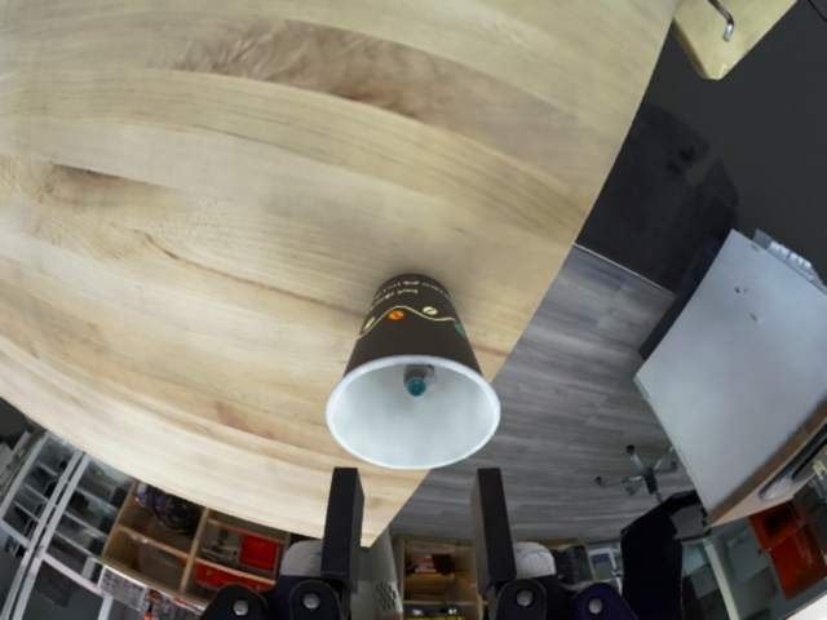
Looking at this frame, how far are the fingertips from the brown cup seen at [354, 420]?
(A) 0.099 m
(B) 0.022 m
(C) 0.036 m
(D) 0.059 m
A
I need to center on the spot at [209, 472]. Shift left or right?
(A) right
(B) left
B
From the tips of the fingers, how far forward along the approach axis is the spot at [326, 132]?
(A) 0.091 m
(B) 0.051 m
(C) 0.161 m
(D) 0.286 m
C
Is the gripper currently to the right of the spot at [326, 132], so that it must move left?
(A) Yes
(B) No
A
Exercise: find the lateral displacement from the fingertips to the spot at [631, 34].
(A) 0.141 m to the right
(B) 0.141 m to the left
A
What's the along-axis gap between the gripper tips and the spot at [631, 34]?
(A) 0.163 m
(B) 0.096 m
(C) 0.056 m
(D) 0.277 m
A
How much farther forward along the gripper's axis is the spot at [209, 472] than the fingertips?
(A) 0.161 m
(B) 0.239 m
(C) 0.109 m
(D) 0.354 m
A
